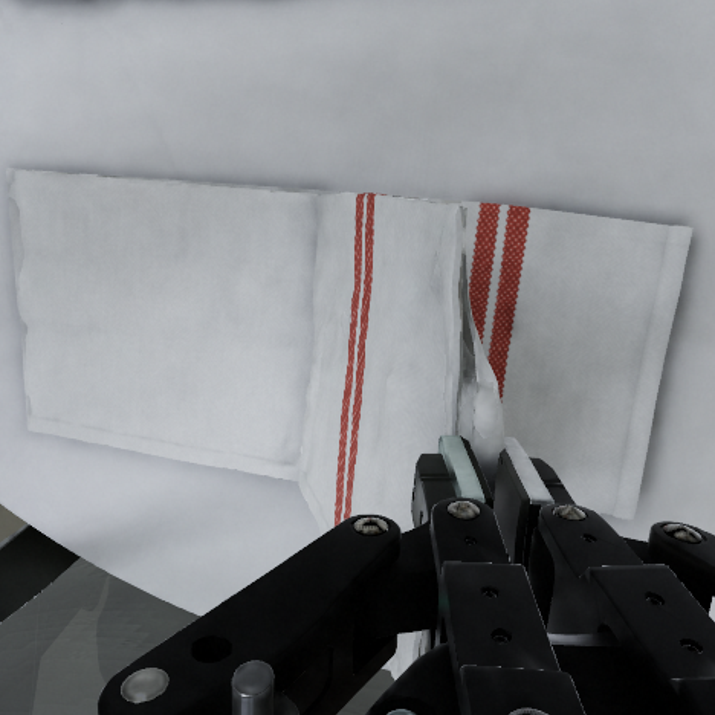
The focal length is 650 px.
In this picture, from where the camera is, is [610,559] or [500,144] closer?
[610,559]

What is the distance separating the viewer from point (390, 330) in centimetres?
21.0

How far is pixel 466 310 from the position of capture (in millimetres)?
166

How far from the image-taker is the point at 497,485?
15.4 centimetres

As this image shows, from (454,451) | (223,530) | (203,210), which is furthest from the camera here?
(223,530)

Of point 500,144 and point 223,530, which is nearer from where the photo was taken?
point 500,144

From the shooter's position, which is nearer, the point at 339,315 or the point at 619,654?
the point at 619,654

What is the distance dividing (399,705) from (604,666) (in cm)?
2.8

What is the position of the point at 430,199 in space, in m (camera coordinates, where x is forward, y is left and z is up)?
(0.304, -0.034, 0.074)

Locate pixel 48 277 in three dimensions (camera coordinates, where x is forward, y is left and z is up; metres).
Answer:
(0.341, 0.163, 0.042)

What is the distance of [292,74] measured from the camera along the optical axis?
30.2cm

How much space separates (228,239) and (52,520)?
21.3cm

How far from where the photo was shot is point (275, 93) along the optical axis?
306 millimetres

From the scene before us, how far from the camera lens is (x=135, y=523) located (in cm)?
38.6

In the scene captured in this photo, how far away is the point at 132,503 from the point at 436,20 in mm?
305

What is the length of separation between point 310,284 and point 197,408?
90 millimetres

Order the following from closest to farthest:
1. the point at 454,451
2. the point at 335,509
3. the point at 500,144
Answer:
the point at 454,451, the point at 335,509, the point at 500,144

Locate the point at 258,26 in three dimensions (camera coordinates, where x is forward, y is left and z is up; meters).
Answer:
(0.299, 0.046, 0.153)

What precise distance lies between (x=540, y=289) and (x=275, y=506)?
0.19 meters

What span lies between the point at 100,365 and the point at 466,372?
0.797 ft

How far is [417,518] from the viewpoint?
0.15 metres

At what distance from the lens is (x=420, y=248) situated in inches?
7.13

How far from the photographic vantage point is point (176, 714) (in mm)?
76
